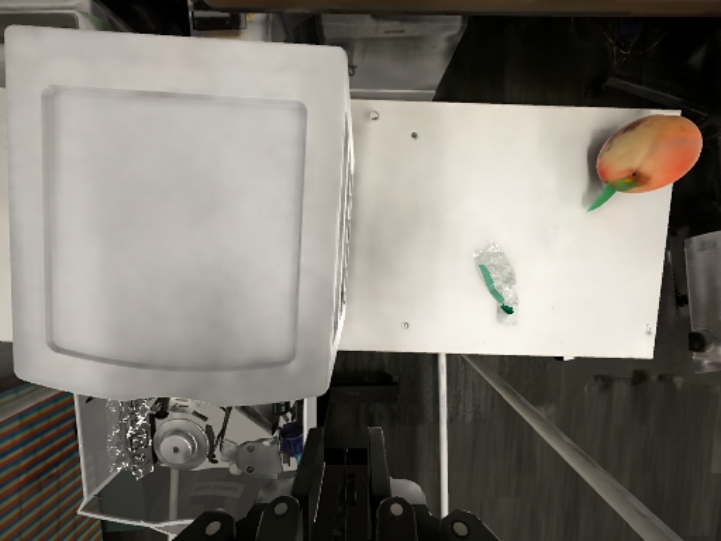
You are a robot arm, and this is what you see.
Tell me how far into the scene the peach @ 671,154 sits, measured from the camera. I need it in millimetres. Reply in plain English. The peach @ 671,154 is at a depth of 251 mm.
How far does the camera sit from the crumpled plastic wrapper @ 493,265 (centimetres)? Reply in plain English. Relative to the camera, the crumpled plastic wrapper @ 493,265 sits at a depth of 31.6 cm.
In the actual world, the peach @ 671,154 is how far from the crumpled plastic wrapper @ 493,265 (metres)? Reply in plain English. The vector from the peach @ 671,154 to the crumpled plastic wrapper @ 493,265 has a length of 0.178 m.
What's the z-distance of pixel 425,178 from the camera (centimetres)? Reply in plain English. Looking through the camera, pixel 425,178 is about 32.0 cm away.
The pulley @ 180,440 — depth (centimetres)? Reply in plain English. The z-distance from the camera to the pulley @ 180,440 is 20.9 cm.
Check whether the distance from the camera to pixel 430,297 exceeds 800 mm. no
